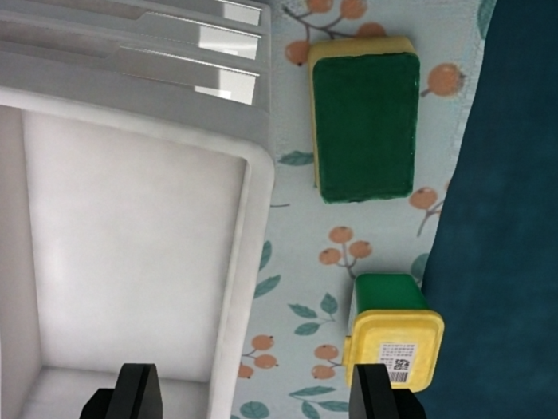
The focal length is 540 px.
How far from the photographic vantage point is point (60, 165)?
20.3 centimetres

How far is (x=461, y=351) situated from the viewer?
54.6 centimetres

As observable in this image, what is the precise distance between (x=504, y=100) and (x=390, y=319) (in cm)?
18.6

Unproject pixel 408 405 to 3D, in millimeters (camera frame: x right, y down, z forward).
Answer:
(28, 42, 117)

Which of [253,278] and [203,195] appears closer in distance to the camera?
[253,278]

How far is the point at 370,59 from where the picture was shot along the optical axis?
0.349 m

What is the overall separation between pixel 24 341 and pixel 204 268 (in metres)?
0.084

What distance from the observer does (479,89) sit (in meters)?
0.394

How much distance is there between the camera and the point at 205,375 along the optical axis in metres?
0.269

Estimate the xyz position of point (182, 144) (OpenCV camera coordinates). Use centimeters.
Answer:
(-3.6, -2.4, 19.8)

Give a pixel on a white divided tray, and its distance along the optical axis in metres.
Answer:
(12,329), 0.213 metres

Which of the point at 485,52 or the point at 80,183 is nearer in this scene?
the point at 80,183

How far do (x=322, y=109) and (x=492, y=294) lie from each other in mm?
263

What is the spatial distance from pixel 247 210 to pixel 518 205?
0.342m

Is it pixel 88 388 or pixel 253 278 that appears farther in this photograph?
pixel 88 388

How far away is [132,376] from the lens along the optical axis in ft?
0.386

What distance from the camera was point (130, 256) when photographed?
0.227m

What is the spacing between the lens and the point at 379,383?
0.383 ft
